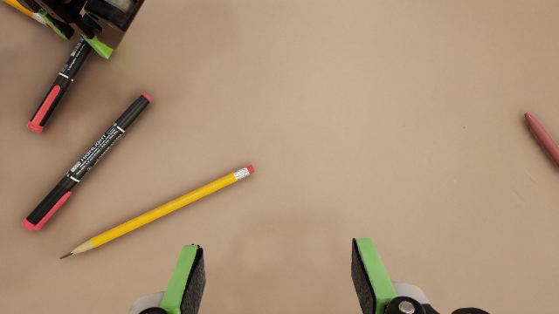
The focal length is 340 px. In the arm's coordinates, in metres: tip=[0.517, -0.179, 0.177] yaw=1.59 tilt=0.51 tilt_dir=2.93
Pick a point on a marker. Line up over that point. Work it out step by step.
Marker: at (76, 64)
Spot straight below the gripper: (260, 229)
Offset right in the image ~ -0.142 m
Offset up in the image ~ 0.139 m
Image right, in the arm's axes = (cos(yaw), sin(yaw)) = (cos(1.59), sin(1.59)) = (-0.019, 1.000)
Image up, in the arm's axes = (-sin(yaw), cos(yaw)) = (-1.000, -0.019)
Move = offset right * image right + offset up * image up = -0.142 * (-0.019, 1.000) + 0.139 * (-1.000, -0.019) = (-0.136, -0.145) m
Goal = tip + move = (0.517, -0.179) + (-0.136, -0.145) = (0.381, -0.324) m
Distance to move = sqrt((-0.136)**2 + (-0.145)**2) = 0.199 m
Lined up to begin with (within 0.02 m)? 0.199 >= 0.02, so no
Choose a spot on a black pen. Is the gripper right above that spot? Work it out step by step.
Black pen: at (65, 180)
Spot straight below the gripper: (260, 229)
Offset right in the image ~ -0.147 m
Offset up in the image ~ 0.046 m
Image right, in the arm's axes = (cos(yaw), sin(yaw)) = (cos(1.59), sin(1.59)) = (-0.019, 1.000)
Image up, in the arm's axes = (-sin(yaw), cos(yaw)) = (-1.000, -0.019)
Move = offset right * image right + offset up * image up = -0.147 * (-0.019, 1.000) + 0.046 * (-1.000, -0.019) = (-0.043, -0.148) m
Goal = tip + move = (0.517, -0.179) + (-0.043, -0.148) = (0.474, -0.327) m
Distance to move = sqrt((-0.043)**2 + (-0.148)**2) = 0.154 m
Lined up (within 0.02 m)? 0.154 >= 0.02, so no
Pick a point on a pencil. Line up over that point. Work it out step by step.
Pencil: at (122, 227)
Spot straight below the gripper: (260, 229)
Offset right in the image ~ -0.107 m
Offset up in the image ~ 0.008 m
Image right, in the arm's axes = (cos(yaw), sin(yaw)) = (cos(1.59), sin(1.59)) = (-0.019, 1.000)
Image up, in the arm's axes = (-sin(yaw), cos(yaw)) = (-1.000, -0.019)
Move = offset right * image right + offset up * image up = -0.107 * (-0.019, 1.000) + 0.008 * (-1.000, -0.019) = (-0.006, -0.107) m
Goal = tip + move = (0.517, -0.179) + (-0.006, -0.107) = (0.511, -0.286) m
Distance to move = sqrt((-0.006)**2 + (-0.107)**2) = 0.107 m
Lined up to begin with (within 0.02 m)? 0.107 >= 0.02, so no
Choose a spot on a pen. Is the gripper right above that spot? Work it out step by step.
Pen: at (555, 150)
Spot straight below the gripper: (260, 229)
Offset right in the image ~ 0.277 m
Offset up in the image ~ 0.057 m
Image right, in the arm's axes = (cos(yaw), sin(yaw)) = (cos(1.59), sin(1.59)) = (-0.019, 1.000)
Image up, in the arm's axes = (-sin(yaw), cos(yaw)) = (-1.000, -0.019)
Move = offset right * image right + offset up * image up = 0.277 * (-0.019, 1.000) + 0.057 * (-1.000, -0.019) = (-0.062, 0.276) m
Goal = tip + move = (0.517, -0.179) + (-0.062, 0.276) = (0.455, 0.097) m
Distance to move = sqrt((-0.062)**2 + 0.276**2) = 0.283 m
Lined up (within 0.02 m)? 0.283 >= 0.02, so no
